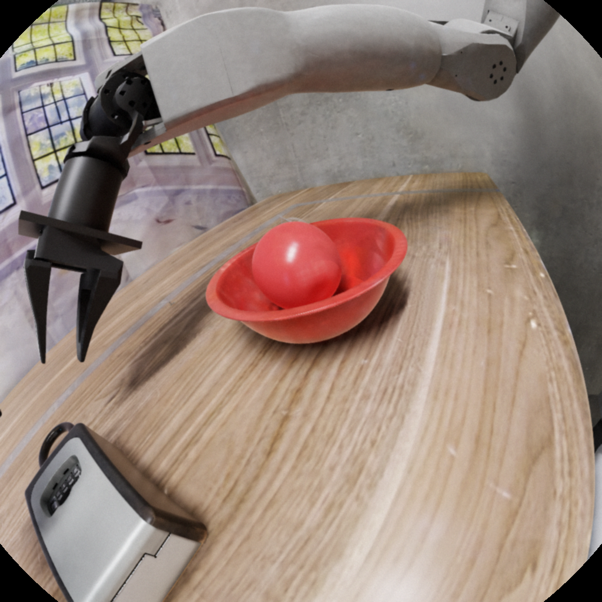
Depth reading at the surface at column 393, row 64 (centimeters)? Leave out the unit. 16.5
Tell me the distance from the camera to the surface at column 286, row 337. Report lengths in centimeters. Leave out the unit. 17.6
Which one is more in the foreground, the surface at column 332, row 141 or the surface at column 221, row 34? surface at column 221, row 34
